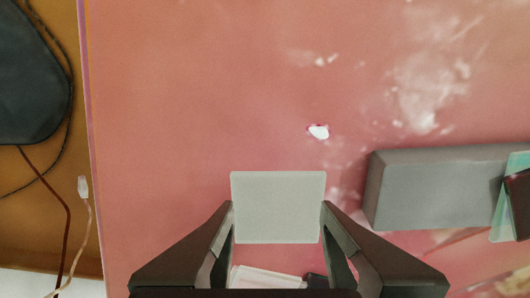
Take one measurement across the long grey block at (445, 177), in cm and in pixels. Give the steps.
Physical span: about 5.6 cm
Opposite edges: (444, 146), (448, 228)
Span in the image = sqrt((448 - 444)^2 + (228 - 146)^2) = 82 px
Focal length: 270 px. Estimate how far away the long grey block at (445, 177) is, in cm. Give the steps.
Distance from the camera = focal length * physical span / span in the image = 270 * 5.6 / 82 = 18.4 cm
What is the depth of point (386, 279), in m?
0.084
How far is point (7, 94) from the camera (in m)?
0.706
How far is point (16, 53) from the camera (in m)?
0.670
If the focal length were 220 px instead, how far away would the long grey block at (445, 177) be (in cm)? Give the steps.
Distance from the camera = focal length * physical span / span in the image = 220 * 5.6 / 82 = 15.0 cm
